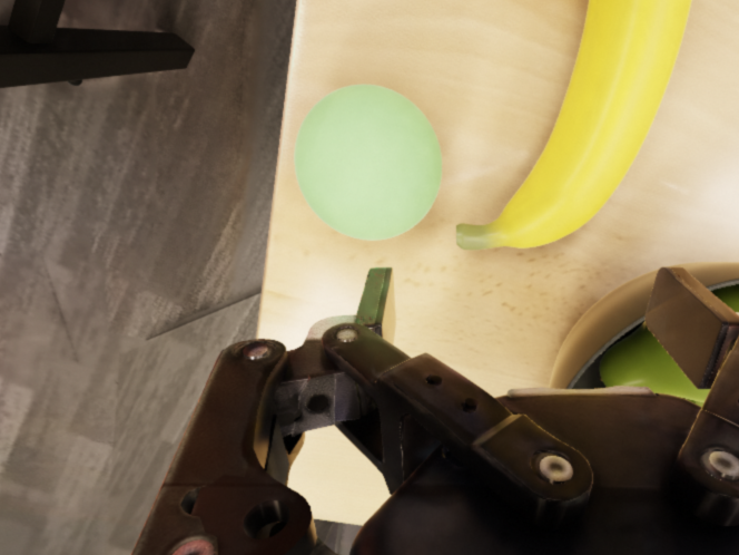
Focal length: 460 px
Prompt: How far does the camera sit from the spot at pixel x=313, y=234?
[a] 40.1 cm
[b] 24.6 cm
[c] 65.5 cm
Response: b

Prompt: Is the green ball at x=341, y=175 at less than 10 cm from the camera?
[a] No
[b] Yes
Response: a

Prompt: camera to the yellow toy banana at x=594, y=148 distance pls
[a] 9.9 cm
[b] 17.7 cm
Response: b

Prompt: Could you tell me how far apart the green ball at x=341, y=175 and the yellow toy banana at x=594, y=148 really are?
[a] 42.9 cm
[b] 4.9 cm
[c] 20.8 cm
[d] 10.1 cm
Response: d

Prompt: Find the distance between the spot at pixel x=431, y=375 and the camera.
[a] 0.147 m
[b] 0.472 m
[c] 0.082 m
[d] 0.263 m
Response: c

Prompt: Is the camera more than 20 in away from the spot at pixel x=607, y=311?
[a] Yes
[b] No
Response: b

